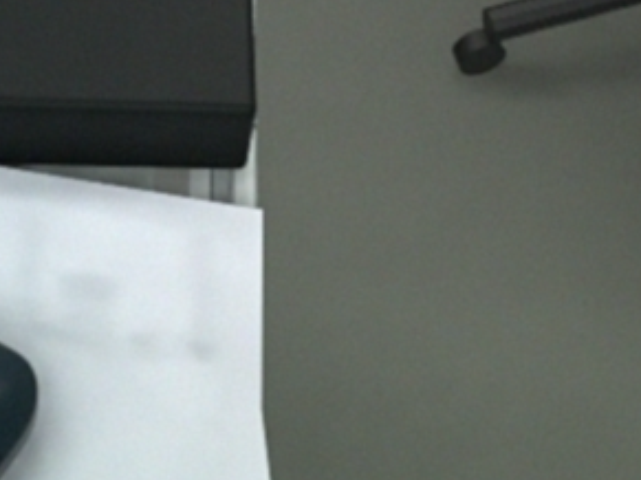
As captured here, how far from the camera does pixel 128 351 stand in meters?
0.644

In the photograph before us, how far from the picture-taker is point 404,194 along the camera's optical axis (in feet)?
5.278

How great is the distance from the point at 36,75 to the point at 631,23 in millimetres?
1219

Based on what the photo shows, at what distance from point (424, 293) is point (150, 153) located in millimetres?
886

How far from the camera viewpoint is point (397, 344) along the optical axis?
152.2 cm

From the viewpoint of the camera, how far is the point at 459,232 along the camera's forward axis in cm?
159.5

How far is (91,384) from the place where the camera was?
2.084 feet

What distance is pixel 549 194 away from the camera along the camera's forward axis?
5.355ft

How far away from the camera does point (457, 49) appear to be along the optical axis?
1668 millimetres

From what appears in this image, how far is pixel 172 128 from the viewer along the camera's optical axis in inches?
26.54

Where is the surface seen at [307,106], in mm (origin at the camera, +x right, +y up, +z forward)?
(-14, 142, 1648)

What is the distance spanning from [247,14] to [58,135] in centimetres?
9.9

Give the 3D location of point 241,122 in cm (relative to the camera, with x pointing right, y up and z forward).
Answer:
(-3.4, 5.1, 67.2)

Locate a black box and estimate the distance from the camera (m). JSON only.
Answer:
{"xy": [117, 73], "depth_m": 0.667}
